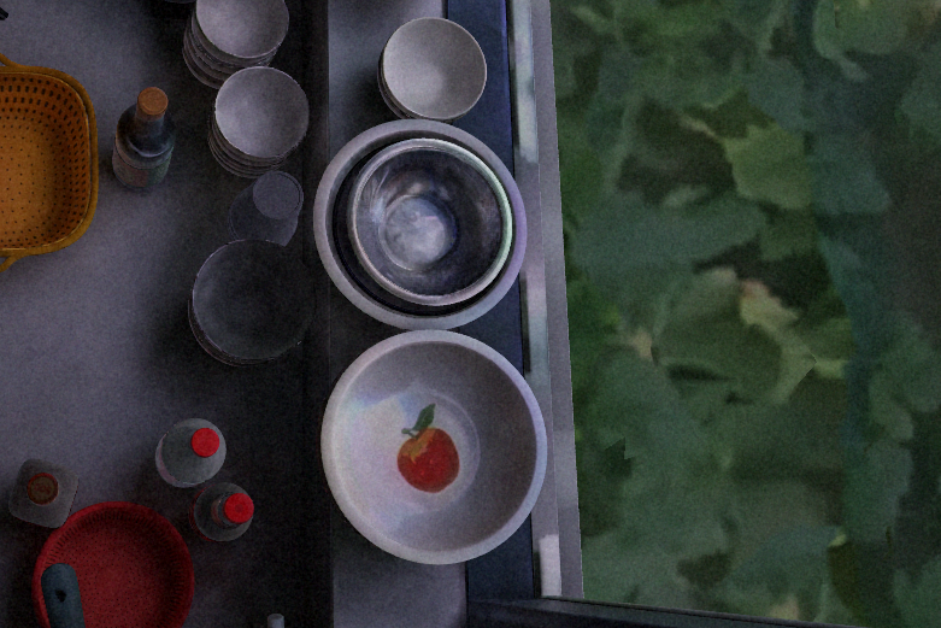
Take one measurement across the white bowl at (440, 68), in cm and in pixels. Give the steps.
Real size ≈ 12.0 cm
Edges: (381, 69), (486, 69)
Size in the image = 486 - 381 = 105 px
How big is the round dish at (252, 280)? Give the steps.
Real size ≈ 14.1 cm
Edges: (191, 300), (316, 300)
Size in the image = 316 - 191 = 125 px
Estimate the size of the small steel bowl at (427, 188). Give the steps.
Real size ≈ 17.9 cm
Edges: (368, 161), (490, 283)
Size in the image = √((490 - 368)² + (283 - 161)²) = 173 px
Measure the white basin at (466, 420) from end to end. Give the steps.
Real size ≈ 22.7 cm
Edges: (351, 364), (516, 529)
Size in the image = √((516 - 351)² + (529 - 364)²) = 233 px
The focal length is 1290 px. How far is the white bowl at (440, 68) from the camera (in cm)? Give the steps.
Distance from the camera = focal length · real size / size in the image = 1290 · 12.0 / 105 = 147.4 cm
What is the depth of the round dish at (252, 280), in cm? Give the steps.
Distance from the camera = focal length · real size / size in the image = 1290 · 14.1 / 125 = 145.5 cm
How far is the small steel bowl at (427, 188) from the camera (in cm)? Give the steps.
Distance from the camera = focal length · real size / size in the image = 1290 · 17.9 / 173 = 133.5 cm
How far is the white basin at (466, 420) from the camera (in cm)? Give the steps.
Distance from the camera = focal length · real size / size in the image = 1290 · 22.7 / 233 = 125.7 cm
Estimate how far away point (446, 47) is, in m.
1.450
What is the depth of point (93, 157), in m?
1.471
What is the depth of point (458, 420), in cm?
134.7
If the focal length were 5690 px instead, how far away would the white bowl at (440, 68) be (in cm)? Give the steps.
Distance from the camera = focal length · real size / size in the image = 5690 · 12.0 / 105 = 650.3 cm
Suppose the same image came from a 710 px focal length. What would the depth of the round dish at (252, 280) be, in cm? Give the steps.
Distance from the camera = focal length · real size / size in the image = 710 · 14.1 / 125 = 80.1 cm
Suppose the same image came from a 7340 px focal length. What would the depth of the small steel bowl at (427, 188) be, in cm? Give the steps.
Distance from the camera = focal length · real size / size in the image = 7340 · 17.9 / 173 = 759.5 cm
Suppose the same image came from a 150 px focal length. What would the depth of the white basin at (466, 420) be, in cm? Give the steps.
Distance from the camera = focal length · real size / size in the image = 150 · 22.7 / 233 = 14.6 cm
